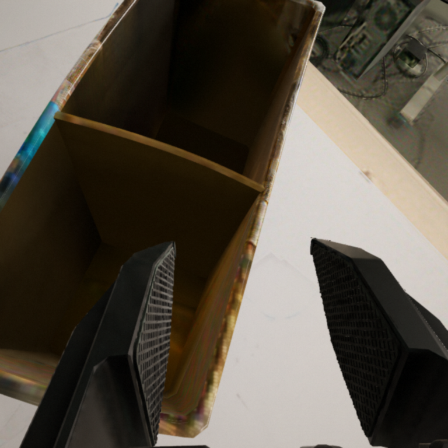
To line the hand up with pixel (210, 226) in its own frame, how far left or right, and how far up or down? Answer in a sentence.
The alignment correction needed for pixel (210, 226) in the end effector's frame is 0.4 inches left and 1.7 inches down.
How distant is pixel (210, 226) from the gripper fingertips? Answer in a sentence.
The gap from the gripper tips to pixel (210, 226) is around 4.0 inches.
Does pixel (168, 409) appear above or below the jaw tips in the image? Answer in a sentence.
Pixel (168, 409) appears below the jaw tips in the image.
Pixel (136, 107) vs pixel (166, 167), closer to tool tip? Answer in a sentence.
Relative to the fingertips, the closer of pixel (136, 107) and pixel (166, 167) is pixel (166, 167).
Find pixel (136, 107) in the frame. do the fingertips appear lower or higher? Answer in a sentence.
In the frame, the fingertips appear lower than pixel (136, 107).
